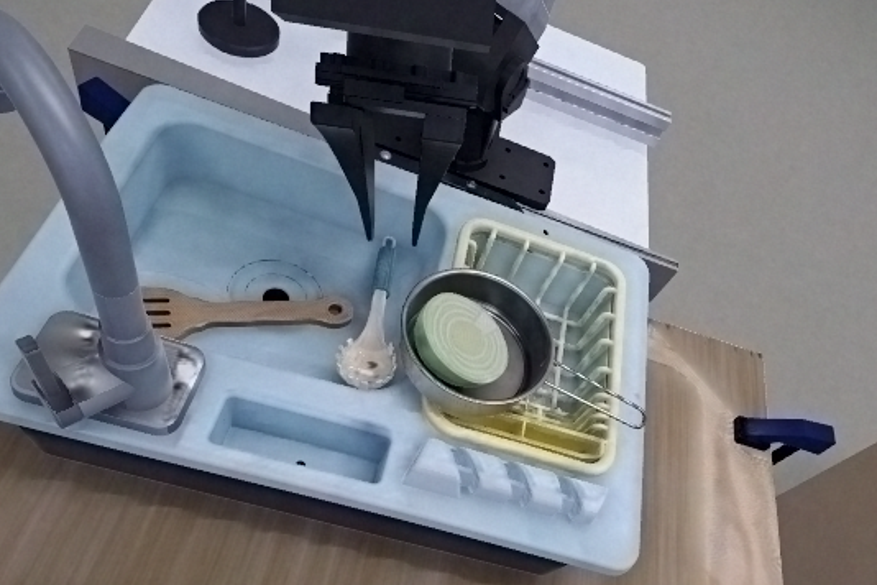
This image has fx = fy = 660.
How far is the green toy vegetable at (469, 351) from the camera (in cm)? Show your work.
Physical span ~ 6.2 cm
Endpoints: (423, 305), (497, 379)
Span in pixels = sqrt((497 - 423)**2 + (379 - 305)**2) = 105 px
Depth = focal length * physical span / span in pixels = 660 * 6.2 / 105 = 39.0 cm
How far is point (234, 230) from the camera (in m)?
0.50
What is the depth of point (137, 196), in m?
0.45
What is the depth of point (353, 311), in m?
0.50
